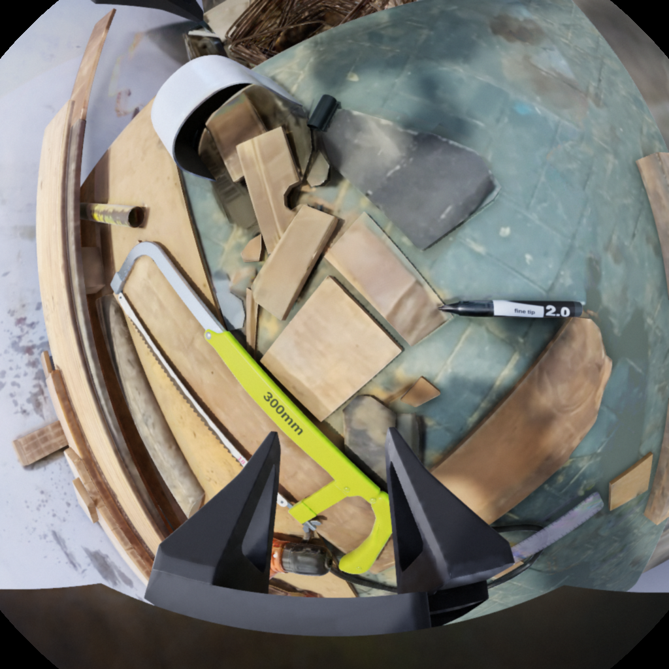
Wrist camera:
dist the tan wood offcut at <324, 328> to the black pen cap at <327, 104>	18.8 centimeters
depth of the surface at <553, 515>	20.6 centimeters
the black pen cap at <327, 104> camera range	19.5 centimeters
the large broken brown board at <527, 447> distance from viewpoint	20.1 centimeters
range the large broken brown board at <527, 447> to the yellow green hacksaw at <234, 352>	26.6 centimeters
nearest pick (the tan wood offcut at <324, 328>, the surface at <196, 531>)	the surface at <196, 531>
